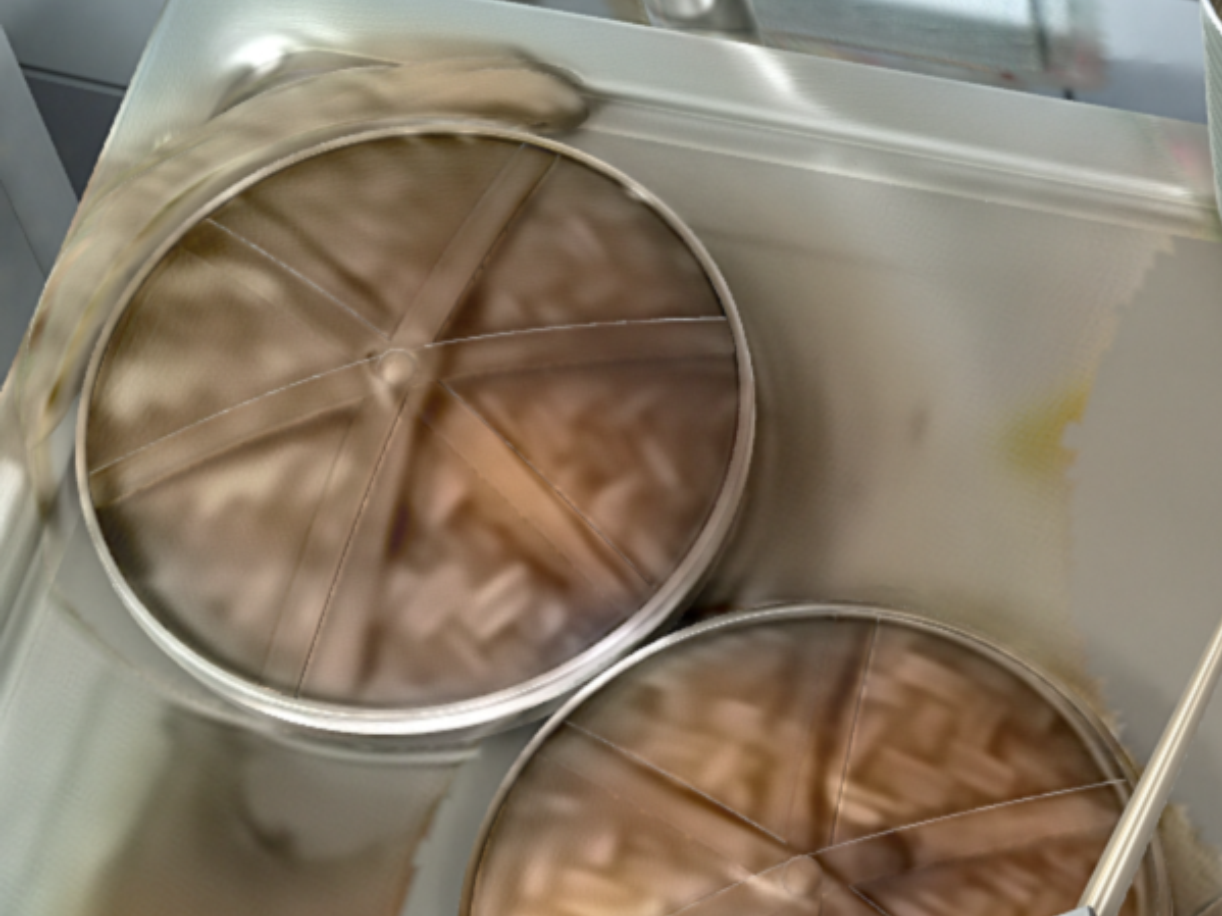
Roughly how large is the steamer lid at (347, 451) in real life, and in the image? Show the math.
Physical span ≈ 29.1 cm
Endpoints: (92, 537), (740, 321)
Span in pixels = √((740 − 92)² + (537 − 321)²) = 683 px
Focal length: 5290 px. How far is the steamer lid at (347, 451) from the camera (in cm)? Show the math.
Depth = focal length × physical span / span in pixels = 5290 × 29.1 / 683 = 225.4 cm
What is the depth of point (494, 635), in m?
2.208
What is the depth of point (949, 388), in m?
2.297
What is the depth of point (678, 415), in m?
2.250
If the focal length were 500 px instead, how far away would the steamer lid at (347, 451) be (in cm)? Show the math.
Depth = focal length × physical span / span in pixels = 500 × 29.1 / 683 = 21.3 cm
